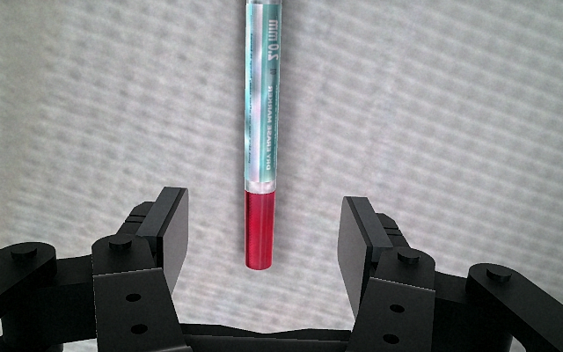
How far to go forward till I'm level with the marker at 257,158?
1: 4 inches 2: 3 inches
1
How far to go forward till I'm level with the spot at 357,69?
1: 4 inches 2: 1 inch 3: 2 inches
1
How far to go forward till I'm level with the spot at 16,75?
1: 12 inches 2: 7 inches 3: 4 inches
3
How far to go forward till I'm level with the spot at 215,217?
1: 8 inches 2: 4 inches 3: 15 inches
2
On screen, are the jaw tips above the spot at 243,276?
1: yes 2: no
1
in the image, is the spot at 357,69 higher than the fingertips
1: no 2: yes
2
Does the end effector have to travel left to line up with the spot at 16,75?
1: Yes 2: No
1
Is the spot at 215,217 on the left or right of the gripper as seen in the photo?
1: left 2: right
1
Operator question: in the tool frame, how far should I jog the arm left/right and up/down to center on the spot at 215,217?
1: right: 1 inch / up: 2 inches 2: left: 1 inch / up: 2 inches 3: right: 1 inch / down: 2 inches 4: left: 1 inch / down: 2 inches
4
